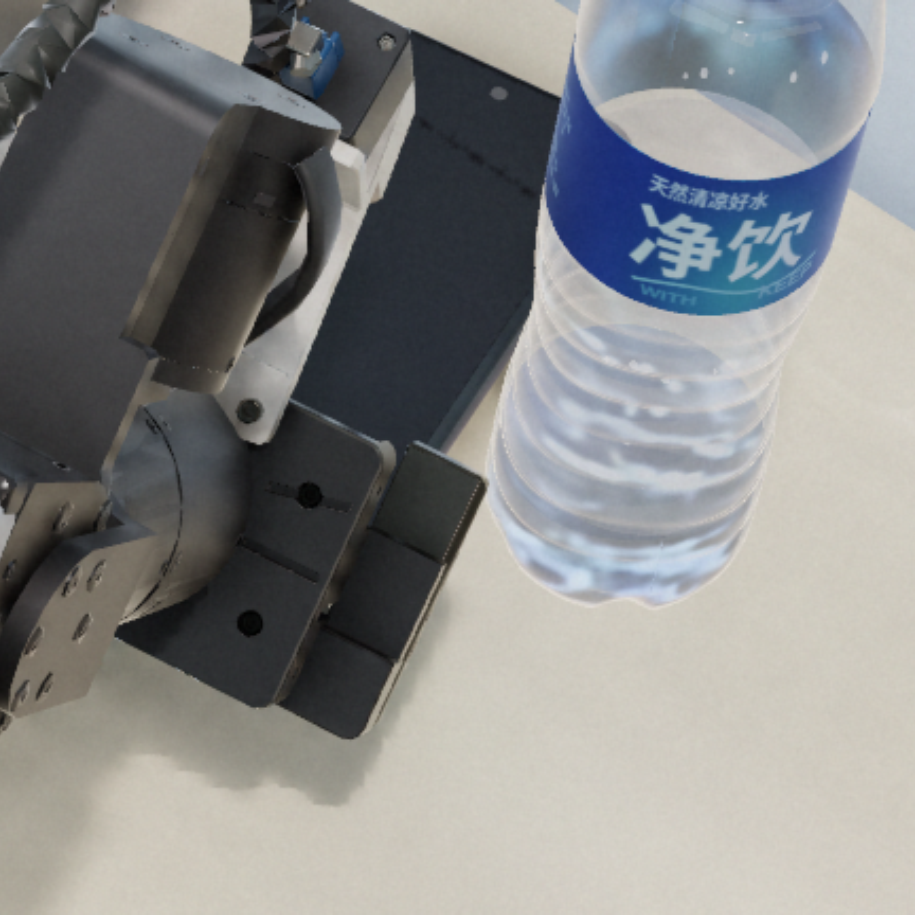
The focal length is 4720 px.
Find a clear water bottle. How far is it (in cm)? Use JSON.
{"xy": [723, 138], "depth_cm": 97.6}
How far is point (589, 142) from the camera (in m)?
1.001
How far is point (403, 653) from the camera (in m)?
1.037
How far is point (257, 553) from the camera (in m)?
1.019
